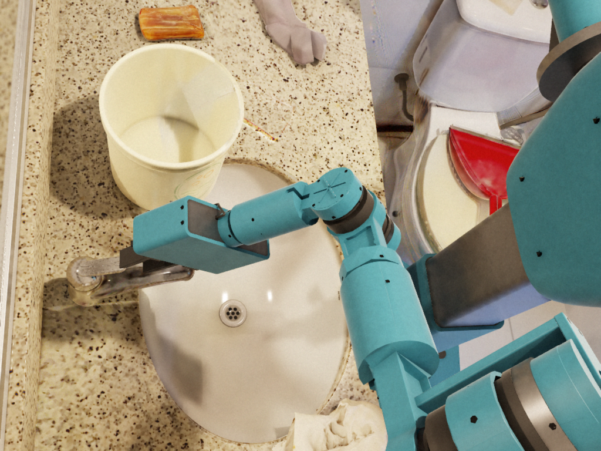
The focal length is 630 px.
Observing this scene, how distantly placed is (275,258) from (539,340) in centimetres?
75.4

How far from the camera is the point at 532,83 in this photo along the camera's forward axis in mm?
1751

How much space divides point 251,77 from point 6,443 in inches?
27.37

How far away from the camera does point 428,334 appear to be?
51.8 centimetres

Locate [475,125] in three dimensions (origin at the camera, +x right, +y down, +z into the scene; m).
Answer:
(0.508, -0.289, 1.841)

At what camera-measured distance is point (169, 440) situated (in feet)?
2.893

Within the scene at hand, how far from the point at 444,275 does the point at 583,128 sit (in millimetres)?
435

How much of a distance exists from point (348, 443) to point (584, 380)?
59.9 cm

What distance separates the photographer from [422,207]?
165.5cm

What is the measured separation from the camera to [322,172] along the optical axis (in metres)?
1.092

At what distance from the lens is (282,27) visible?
3.760 ft

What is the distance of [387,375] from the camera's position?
1.616ft

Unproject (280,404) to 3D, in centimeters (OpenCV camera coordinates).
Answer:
(-3.2, 29.0, 102.5)

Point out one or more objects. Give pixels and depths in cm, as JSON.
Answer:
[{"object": "cream tub", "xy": [169, 105], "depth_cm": 102.5}, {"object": "amber brown soap bar", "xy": [175, 23], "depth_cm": 109.5}, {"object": "lavender cloth", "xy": [291, 38], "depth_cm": 114.1}, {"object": "tap lever", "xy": [81, 276], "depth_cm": 83.8}]

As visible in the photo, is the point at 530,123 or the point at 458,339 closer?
the point at 458,339

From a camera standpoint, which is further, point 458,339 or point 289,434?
point 458,339

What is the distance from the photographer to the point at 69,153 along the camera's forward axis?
0.996 meters

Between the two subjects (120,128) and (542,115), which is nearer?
(120,128)
